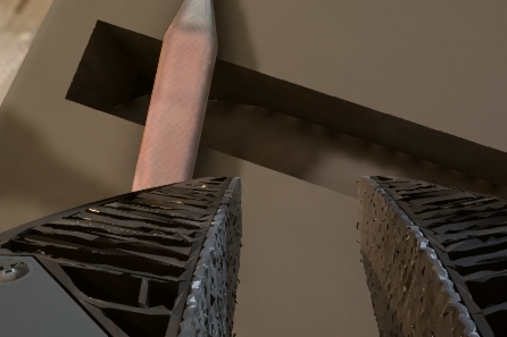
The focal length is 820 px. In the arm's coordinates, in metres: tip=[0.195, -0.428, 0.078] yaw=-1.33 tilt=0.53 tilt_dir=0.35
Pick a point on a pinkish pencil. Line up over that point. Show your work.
Pinkish pencil: pixel (182, 116)
Going straight down, the gripper lands at: (309, 251)
Offset right in the picture ≈ -0.037 m
Offset up in the picture ≈ 0.040 m
Picture right, in the arm's axes = (cos(yaw), sin(yaw)) = (cos(-1.33), sin(-1.33)) = (0.238, -0.971)
Picture up, in the arm's axes = (-sin(yaw), cos(yaw)) = (0.971, 0.238)
Move = offset right × picture right + offset up × picture up = -0.037 × (0.238, -0.971) + 0.040 × (0.971, 0.238) = (0.030, 0.045) m
New position = tip + move = (0.195, -0.428) + (0.030, 0.045) = (0.225, -0.383) m
Length of the move = √(0.030² + 0.045²) = 0.054 m
Lined up before moving (within 0.02 m)? 0.054 ≥ 0.02, so no
